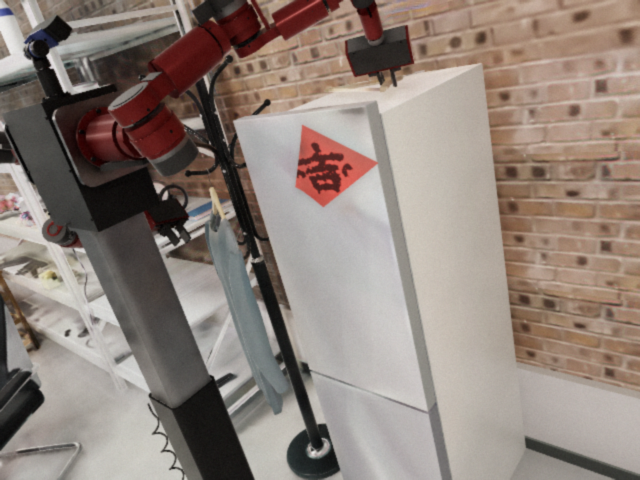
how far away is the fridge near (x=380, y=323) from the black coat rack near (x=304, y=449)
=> 3.9 ft.
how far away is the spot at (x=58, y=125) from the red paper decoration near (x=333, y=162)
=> 2.0 ft.
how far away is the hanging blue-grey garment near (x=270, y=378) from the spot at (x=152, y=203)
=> 2.3 ft.
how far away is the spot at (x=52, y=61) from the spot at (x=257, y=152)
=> 3.1 ft.
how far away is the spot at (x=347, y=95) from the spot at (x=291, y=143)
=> 1.1 ft.
